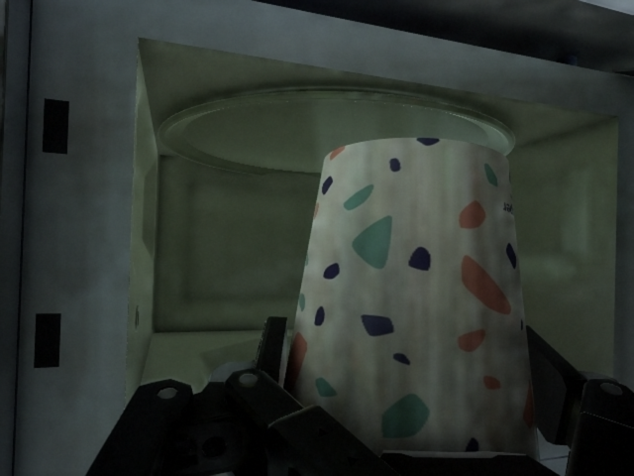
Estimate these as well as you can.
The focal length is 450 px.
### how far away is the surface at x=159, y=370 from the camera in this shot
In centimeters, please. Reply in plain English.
The distance between the lens and the surface at x=159, y=370 is 33.8 centimeters.

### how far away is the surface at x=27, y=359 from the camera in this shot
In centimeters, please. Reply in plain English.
The distance between the lens and the surface at x=27, y=359 is 19.7 centimeters.

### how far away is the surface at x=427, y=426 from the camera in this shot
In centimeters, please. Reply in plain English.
The distance between the lens and the surface at x=427, y=426 is 10.6 centimeters.

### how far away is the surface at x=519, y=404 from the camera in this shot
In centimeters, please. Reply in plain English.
The distance between the lens and the surface at x=519, y=404 is 11.5 centimeters.

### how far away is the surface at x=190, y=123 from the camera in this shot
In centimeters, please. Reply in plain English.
The distance between the lens and the surface at x=190, y=123 is 33.8 centimeters.

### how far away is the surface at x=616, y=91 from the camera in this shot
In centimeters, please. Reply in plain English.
The distance between the lens and the surface at x=616, y=91 is 30.5 centimeters.

